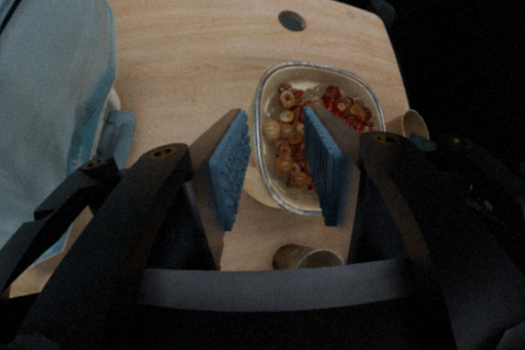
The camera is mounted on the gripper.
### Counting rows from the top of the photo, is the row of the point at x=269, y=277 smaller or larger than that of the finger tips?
Larger.

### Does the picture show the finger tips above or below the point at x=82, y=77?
Below.

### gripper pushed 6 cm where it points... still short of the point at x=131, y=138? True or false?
True.

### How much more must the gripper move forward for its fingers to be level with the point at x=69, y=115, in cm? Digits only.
1.5

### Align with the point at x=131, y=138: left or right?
left

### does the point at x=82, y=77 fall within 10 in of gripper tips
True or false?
True.

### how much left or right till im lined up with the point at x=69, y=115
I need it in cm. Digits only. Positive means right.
-13.6

